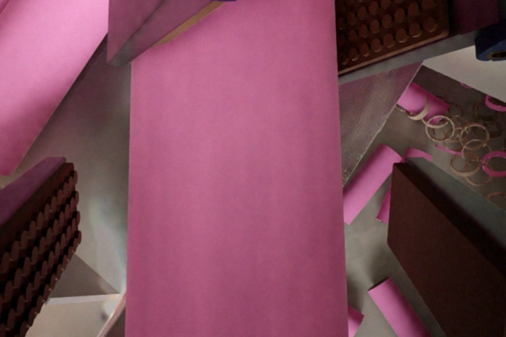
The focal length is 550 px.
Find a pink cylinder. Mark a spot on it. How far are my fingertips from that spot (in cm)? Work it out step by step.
Where the fingertips would meet: at (234, 187), depth ≈ 13.6 cm
Pink cylinder: at (374, 163), depth ≈ 109.3 cm
Ahead = object depth − fingertip depth = 109.3 − 13.6 = 95.7 cm
Right of the fingertips ≈ 29.2 cm
Down from the fingertips ≈ 5.6 cm
Total distance = √(ahead² + right² + down²) = √(95.7² + 29.2² + 5.6²) = 100.2 cm
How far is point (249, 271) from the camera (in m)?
0.11
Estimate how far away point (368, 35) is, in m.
0.14
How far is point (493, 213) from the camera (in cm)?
9.2
